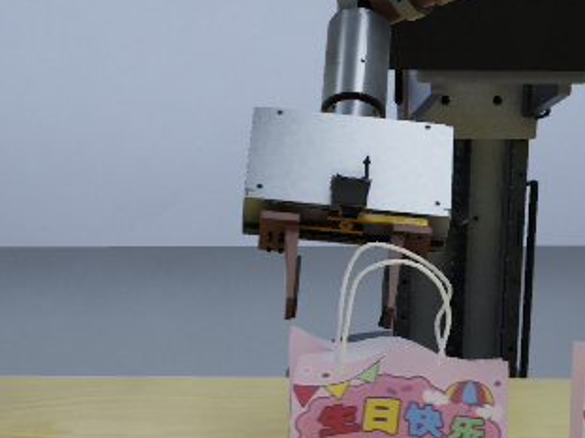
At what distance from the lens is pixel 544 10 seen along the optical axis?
5.088 feet

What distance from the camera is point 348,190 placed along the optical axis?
3.892ft

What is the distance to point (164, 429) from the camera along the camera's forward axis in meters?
1.537

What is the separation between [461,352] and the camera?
1.937 metres

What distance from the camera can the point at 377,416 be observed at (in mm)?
1173

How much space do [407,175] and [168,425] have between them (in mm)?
421

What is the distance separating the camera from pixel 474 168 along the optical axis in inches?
74.67

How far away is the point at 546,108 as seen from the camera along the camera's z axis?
67.44 inches

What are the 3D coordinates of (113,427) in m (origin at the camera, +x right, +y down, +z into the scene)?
(-0.156, 0.182, 1.540)

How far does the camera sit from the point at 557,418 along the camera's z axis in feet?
5.127

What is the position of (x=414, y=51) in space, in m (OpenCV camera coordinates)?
(0.108, -0.148, 1.558)
